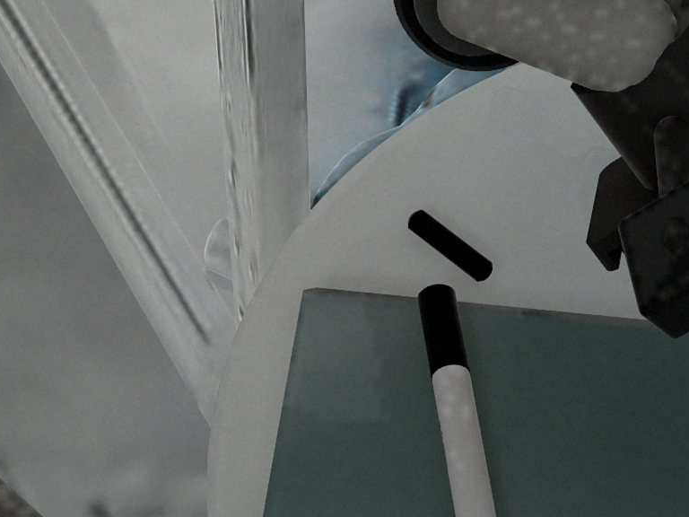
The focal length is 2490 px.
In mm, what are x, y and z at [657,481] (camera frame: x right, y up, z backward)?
(120, -85, -954)

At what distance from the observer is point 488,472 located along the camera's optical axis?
37.67 inches

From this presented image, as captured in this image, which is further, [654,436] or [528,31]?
[654,436]

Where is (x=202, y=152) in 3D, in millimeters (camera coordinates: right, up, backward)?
(-99, 74, -1738)

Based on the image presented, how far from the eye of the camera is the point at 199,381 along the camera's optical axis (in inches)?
64.68

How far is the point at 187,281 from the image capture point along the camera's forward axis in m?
1.669

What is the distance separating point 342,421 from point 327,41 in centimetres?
86.3

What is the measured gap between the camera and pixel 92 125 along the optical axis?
5.777ft

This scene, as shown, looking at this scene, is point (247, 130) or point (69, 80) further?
point (69, 80)

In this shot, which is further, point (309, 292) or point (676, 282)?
point (309, 292)

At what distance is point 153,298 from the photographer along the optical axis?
1.683 metres

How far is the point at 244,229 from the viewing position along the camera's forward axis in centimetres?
139.5

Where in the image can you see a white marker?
(468, 452)

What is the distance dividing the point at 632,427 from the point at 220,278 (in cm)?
72.3

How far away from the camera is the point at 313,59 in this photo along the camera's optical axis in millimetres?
1795

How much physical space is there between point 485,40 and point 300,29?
0.428 meters

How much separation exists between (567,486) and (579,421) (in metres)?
0.032

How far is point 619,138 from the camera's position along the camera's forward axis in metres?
0.876
